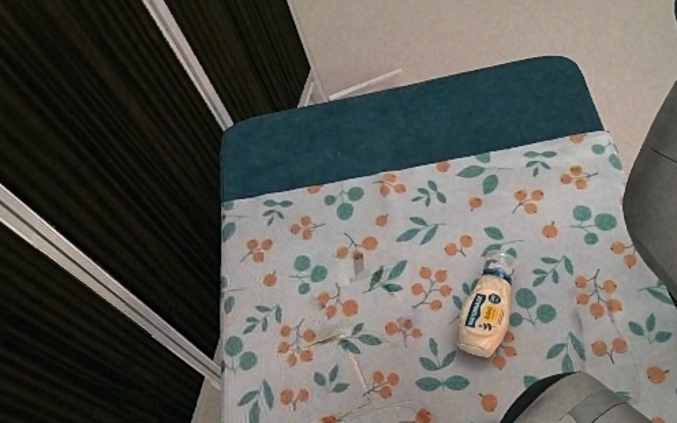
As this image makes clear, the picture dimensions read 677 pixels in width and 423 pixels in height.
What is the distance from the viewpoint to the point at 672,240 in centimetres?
45.2

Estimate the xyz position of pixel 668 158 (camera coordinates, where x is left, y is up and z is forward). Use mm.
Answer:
(-230, 36, 449)

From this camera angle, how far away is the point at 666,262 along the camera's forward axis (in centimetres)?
45.9

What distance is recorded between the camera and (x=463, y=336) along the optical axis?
958 mm

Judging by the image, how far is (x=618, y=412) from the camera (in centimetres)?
53.0

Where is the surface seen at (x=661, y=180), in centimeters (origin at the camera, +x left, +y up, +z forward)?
(-22.8, 2.1, 45.3)

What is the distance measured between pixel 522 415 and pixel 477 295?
429 millimetres

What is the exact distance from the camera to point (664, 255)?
0.459m

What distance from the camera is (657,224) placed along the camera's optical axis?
0.459 m

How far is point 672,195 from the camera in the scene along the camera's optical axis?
447 millimetres

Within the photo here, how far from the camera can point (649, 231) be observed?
1.527 feet
